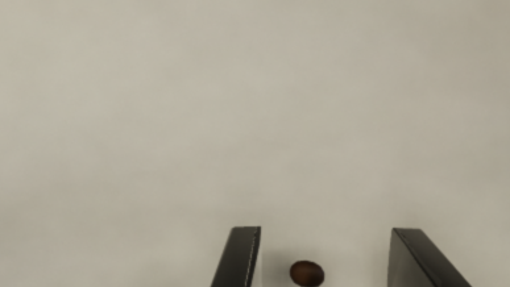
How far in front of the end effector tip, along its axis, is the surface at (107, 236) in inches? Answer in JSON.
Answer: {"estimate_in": 0.8}
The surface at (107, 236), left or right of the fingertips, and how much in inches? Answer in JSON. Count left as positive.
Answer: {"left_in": 2.4}
